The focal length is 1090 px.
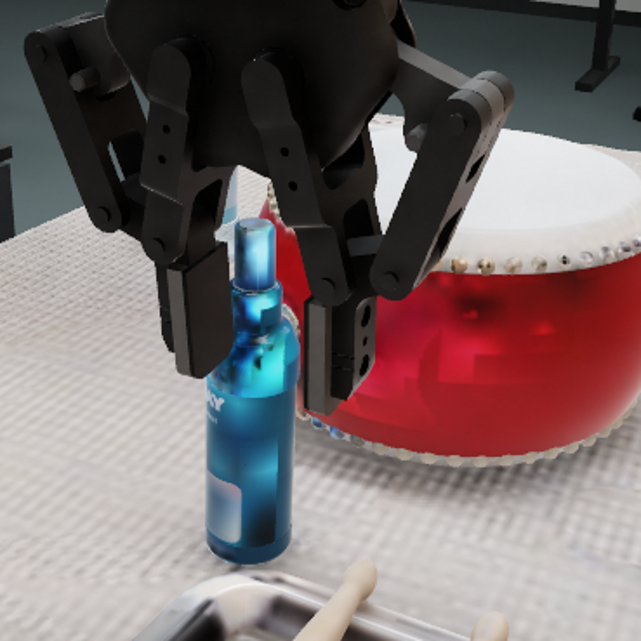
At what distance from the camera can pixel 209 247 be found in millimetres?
321

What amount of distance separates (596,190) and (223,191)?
307 mm

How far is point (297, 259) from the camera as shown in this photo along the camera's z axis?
1.787ft

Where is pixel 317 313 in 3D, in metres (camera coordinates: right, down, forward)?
(-0.001, -0.002, 0.295)

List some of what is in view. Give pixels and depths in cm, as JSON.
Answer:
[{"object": "blue spray bottle", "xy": [242, 520], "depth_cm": 48.1}]

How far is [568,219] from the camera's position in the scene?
526mm

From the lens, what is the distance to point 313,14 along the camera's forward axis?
0.254 meters

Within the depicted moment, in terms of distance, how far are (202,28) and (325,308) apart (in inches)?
3.13

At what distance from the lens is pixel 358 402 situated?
0.540 meters

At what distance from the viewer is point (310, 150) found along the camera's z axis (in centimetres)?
26.7

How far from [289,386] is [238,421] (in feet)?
0.083

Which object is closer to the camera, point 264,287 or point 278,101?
point 278,101

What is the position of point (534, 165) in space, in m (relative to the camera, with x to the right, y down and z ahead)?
(0.120, -0.087, 0.604)

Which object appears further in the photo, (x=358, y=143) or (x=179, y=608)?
(x=179, y=608)

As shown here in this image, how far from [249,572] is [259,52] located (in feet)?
0.846

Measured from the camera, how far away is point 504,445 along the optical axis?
541mm

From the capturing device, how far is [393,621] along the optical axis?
1.423ft
